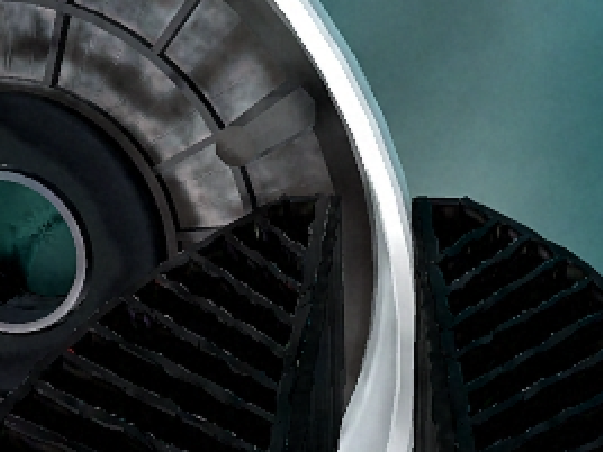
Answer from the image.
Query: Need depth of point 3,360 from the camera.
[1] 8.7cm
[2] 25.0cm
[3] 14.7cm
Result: [3]
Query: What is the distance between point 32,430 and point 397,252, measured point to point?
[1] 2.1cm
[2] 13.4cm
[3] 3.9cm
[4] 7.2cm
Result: [3]
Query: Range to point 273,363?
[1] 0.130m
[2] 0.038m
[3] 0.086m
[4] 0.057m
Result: [3]
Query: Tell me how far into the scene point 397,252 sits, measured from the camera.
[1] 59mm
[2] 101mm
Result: [2]
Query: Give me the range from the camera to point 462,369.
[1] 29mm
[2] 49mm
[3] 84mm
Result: [3]
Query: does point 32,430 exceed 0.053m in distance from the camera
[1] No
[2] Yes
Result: [2]
